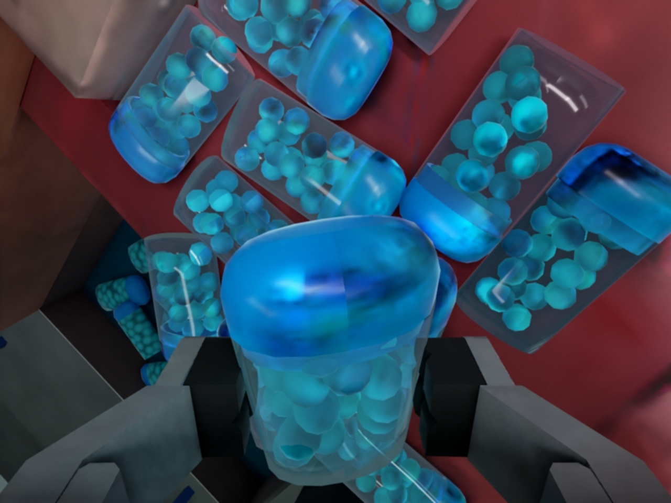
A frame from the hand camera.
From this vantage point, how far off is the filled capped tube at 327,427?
86 millimeters.
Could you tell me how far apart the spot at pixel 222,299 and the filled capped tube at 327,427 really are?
36 millimeters.
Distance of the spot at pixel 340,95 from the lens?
141 millimeters.
